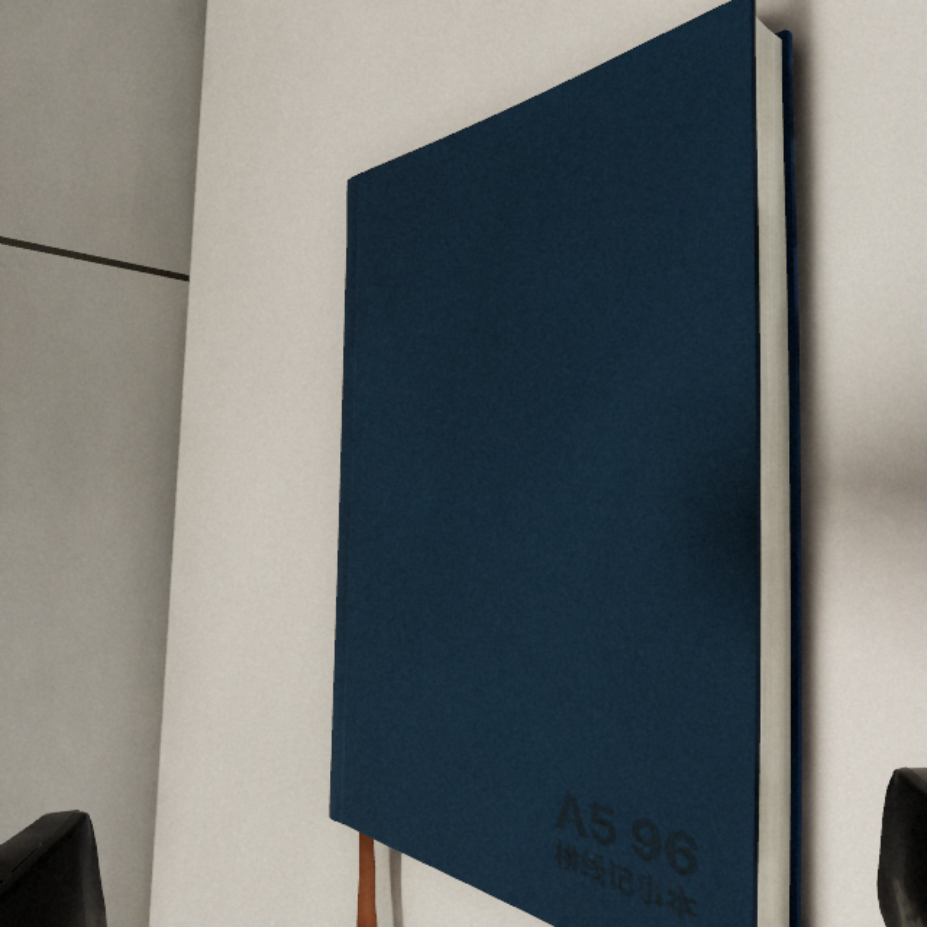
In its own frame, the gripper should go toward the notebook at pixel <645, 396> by 4 cm right and 5 cm up.
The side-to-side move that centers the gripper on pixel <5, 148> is 19 cm left.
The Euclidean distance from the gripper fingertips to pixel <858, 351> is 13 cm.
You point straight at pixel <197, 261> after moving 12 cm left and 8 cm up.
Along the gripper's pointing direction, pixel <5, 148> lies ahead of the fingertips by 28 cm.
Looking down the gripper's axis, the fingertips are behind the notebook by 10 cm.
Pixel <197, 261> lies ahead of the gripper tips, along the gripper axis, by 32 cm.
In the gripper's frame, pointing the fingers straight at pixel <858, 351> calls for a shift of 8 cm right and 6 cm up.
